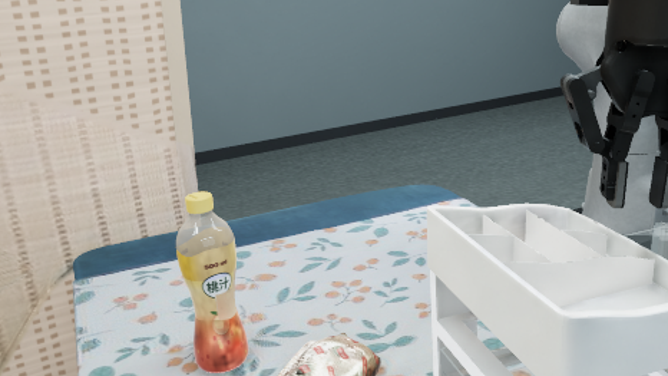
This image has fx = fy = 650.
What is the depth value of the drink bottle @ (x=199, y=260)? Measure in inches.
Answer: 29.4
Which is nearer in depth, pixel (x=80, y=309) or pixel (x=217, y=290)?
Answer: pixel (x=217, y=290)
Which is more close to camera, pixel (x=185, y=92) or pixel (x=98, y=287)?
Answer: pixel (x=98, y=287)
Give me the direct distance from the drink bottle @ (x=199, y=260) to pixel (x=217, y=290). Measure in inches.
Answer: 1.8
